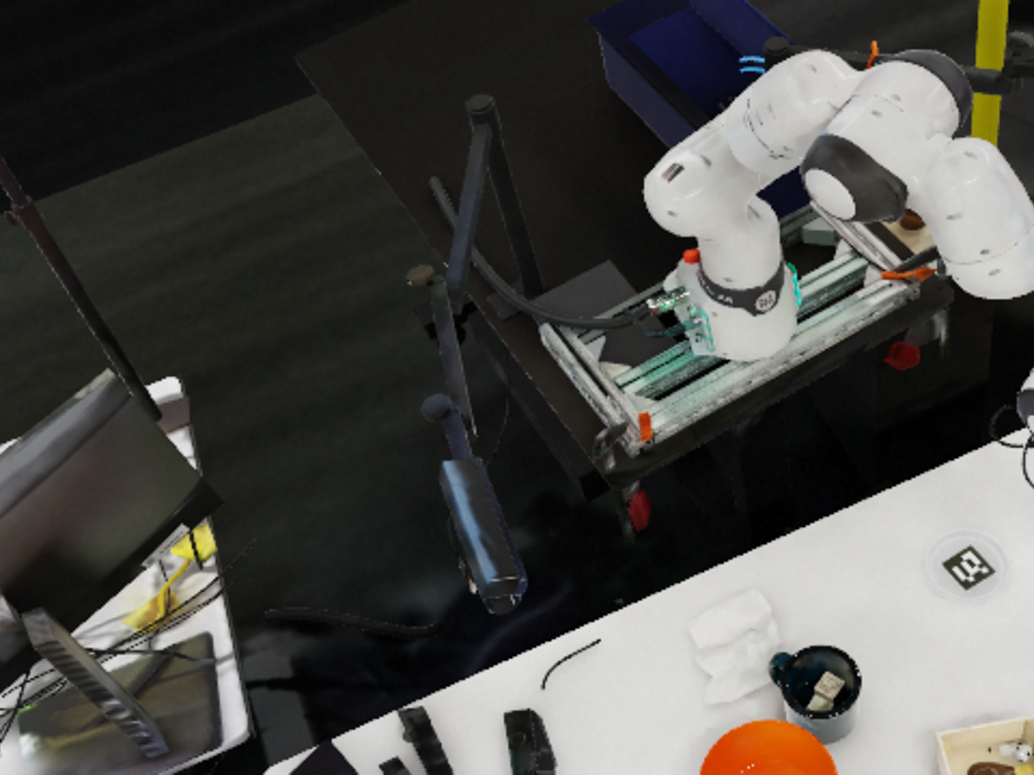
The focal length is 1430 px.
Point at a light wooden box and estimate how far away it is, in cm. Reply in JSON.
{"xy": [957, 758], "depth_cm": 184.1}
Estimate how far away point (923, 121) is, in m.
1.514
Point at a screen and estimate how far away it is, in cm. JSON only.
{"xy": [82, 476], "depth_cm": 176.2}
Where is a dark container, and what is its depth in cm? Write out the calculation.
Position in the image: (785, 670)
Endpoints: (804, 648), (841, 740)
Size in pixels = sqrt((841 - 804)^2 + (740 - 648)^2) = 99 px
Real size ≈ 12.9 cm
Depth = focal length * real size / size in pixels = 1430 * 12.9 / 99 = 186.3 cm
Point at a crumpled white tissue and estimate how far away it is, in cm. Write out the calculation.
Position in the image: (739, 657)
Endpoints: (714, 607), (754, 688)
Size in pixels = sqrt((754 - 714)^2 + (688 - 607)^2) = 90 px
Real size ≈ 13.0 cm
Depth = focal length * real size / size in pixels = 1430 * 13.0 / 90 = 206.6 cm
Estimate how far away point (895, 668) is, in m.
1.933
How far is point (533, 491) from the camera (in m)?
3.136
